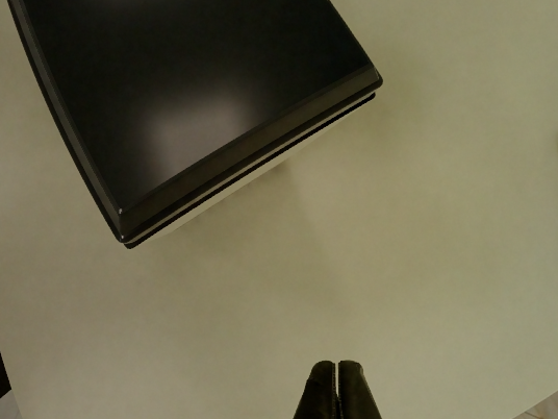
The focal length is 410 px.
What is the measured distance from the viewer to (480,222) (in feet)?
1.138

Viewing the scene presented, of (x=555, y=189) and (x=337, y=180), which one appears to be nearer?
(x=337, y=180)

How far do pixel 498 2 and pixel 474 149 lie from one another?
187 mm

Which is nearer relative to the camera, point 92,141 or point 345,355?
point 92,141

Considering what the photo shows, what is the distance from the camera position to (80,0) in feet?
0.391

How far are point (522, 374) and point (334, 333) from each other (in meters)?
0.218

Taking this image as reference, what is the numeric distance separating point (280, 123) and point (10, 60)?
0.955ft

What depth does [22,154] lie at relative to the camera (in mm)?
282

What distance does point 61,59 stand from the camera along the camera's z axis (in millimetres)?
118

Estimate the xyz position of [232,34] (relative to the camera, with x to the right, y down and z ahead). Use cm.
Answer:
(-1.6, -5.8, 12.8)

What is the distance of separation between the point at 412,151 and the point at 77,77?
286 mm

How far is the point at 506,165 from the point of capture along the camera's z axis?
1.169 feet

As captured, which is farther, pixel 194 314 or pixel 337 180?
pixel 337 180

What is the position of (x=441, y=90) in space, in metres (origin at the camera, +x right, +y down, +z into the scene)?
(0.150, -0.111, 0.348)

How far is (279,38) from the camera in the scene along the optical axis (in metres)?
0.131

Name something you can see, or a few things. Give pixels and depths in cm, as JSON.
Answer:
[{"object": "black box lid", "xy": [180, 5], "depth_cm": 12.5}]

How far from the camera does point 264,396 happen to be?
12.00 inches

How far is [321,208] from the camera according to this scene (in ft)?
1.055
